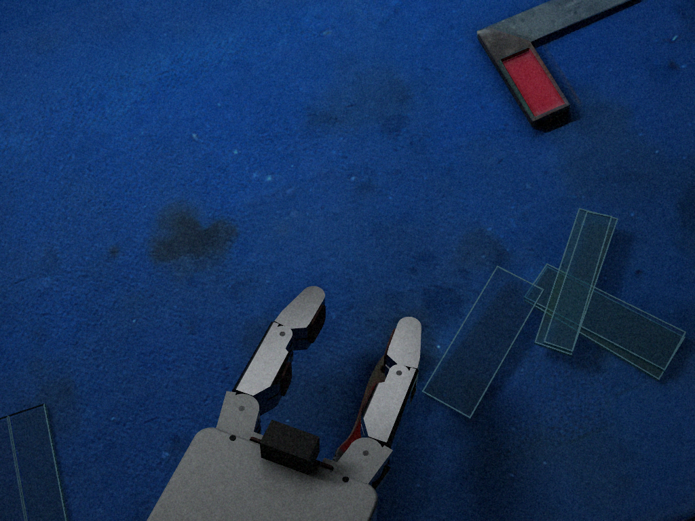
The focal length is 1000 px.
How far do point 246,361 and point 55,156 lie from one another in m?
0.32

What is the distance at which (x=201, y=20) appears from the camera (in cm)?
111.0

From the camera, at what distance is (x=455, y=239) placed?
97.6 cm

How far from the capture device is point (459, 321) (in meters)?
0.94

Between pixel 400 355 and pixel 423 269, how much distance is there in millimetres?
143

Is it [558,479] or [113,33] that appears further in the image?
[113,33]

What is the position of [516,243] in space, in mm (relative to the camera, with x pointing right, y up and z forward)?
(164, 16, 968)

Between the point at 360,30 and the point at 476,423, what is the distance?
449 millimetres

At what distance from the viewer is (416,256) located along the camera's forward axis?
972mm

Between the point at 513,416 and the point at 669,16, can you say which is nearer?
the point at 513,416

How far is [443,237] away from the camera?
978 mm

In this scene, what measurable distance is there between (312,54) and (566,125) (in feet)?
0.92

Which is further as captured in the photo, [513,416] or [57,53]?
[57,53]

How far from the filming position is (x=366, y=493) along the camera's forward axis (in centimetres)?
75.8

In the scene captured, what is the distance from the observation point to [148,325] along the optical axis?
970mm

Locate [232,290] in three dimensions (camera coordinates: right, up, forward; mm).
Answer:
(-113, -29, 977)

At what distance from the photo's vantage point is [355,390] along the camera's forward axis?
3.035 feet
